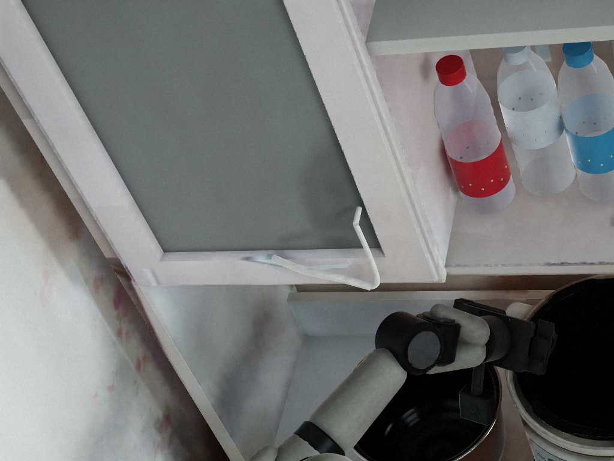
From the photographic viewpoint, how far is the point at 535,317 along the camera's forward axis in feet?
6.57

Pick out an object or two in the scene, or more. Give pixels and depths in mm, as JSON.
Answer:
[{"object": "water bottle", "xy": [483, 174], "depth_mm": 1694}]

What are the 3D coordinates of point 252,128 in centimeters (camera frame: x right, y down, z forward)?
(-5.6, -10.5, 158.5)

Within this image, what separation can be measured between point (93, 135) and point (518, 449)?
827 millimetres

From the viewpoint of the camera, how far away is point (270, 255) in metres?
1.75

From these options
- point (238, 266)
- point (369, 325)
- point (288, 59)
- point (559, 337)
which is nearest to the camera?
point (288, 59)

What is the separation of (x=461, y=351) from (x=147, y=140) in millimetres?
494

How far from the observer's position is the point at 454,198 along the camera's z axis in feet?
5.80

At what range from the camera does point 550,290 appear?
85.94 inches

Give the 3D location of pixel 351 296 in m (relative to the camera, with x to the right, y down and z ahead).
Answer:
(0.065, 0.098, 2.280)

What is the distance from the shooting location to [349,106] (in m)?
1.51

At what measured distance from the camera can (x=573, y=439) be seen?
1.89m

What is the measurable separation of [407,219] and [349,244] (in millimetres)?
95

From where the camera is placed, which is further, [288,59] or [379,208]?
[379,208]

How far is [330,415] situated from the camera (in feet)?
5.81

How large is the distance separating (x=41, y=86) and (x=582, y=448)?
0.79 m

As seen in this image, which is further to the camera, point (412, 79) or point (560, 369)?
point (560, 369)

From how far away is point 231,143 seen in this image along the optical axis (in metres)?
1.61
